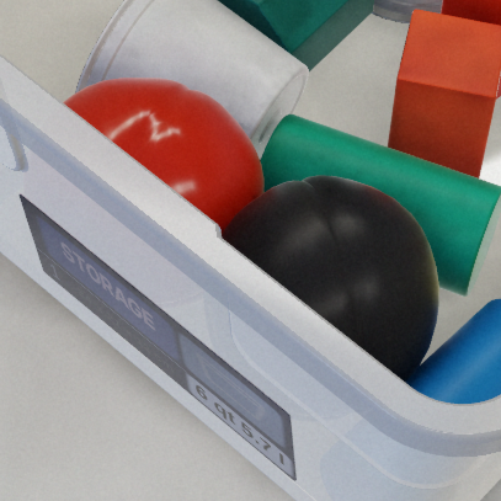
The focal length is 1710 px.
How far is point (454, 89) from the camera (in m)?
0.44
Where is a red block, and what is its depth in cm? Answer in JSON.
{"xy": [449, 88], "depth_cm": 43.6}
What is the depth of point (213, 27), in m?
0.44
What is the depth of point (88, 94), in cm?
40.9
